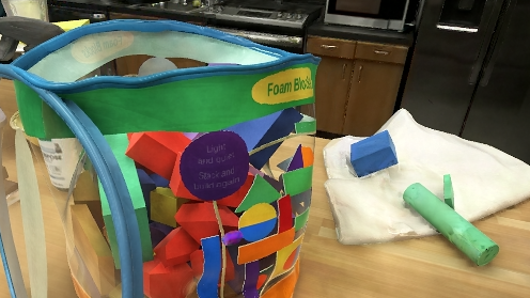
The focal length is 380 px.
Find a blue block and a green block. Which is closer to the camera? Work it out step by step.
Blue block: at (369, 157), depth ≈ 66.7 cm
Green block: at (477, 239), depth ≈ 50.7 cm
Compare the depths: 50.7 < 66.7
Answer: green block
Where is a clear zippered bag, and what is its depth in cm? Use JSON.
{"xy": [111, 118], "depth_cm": 27.5}
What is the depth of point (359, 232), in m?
0.552
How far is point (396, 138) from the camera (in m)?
0.771
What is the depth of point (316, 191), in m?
0.658
